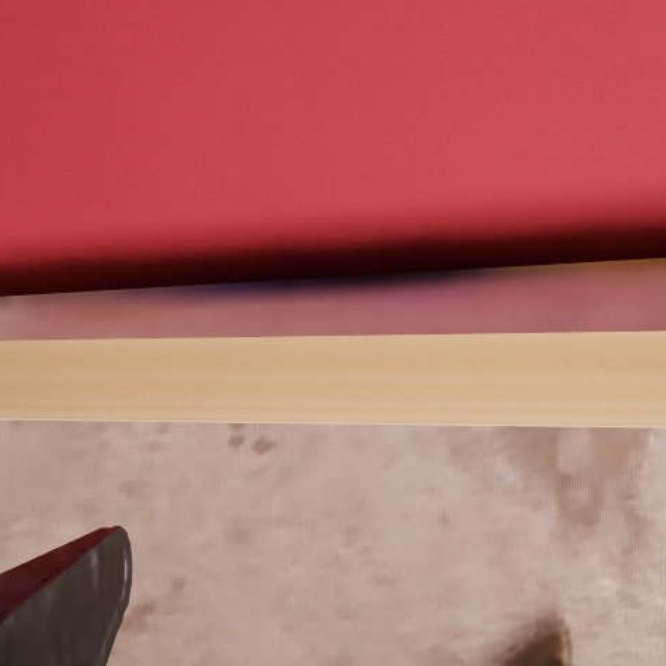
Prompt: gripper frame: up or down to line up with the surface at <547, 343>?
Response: down

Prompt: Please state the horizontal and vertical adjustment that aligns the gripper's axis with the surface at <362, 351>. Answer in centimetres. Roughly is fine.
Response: left by 4cm, down by 5cm

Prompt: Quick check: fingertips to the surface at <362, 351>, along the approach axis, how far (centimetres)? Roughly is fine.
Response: 23cm

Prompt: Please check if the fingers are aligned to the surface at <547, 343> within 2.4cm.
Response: nope

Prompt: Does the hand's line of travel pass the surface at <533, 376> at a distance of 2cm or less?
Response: nope

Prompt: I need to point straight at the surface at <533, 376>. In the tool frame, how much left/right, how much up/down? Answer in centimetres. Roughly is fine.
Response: right by 1cm, down by 5cm

